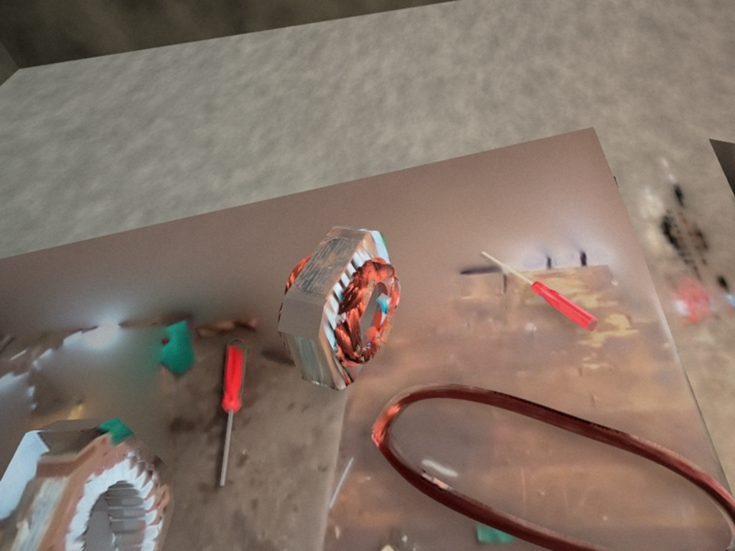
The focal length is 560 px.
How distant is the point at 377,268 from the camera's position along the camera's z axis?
49.9cm

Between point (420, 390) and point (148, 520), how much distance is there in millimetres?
244

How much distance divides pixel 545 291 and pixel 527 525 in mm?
227

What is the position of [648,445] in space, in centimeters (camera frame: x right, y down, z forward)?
(21.4, 12.9, 42.4)

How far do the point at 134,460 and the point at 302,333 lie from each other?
0.160 metres

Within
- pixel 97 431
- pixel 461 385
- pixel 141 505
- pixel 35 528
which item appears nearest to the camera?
pixel 35 528

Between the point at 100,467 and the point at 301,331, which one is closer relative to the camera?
the point at 100,467

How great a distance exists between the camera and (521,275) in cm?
57.3

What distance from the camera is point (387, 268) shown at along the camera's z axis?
506 mm

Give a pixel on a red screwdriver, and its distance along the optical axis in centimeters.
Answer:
(540,290), 54.9 centimeters

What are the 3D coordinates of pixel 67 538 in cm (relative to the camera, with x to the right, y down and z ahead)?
(-19.2, 16.9, 35.7)

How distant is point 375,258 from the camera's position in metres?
0.511

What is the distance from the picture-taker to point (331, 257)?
1.608 feet

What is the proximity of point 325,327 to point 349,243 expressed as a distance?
0.271 ft

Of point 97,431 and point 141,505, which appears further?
point 141,505

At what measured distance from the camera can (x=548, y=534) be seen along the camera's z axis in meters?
0.395

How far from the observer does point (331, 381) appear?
0.497 metres

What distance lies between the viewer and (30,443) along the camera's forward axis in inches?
15.27
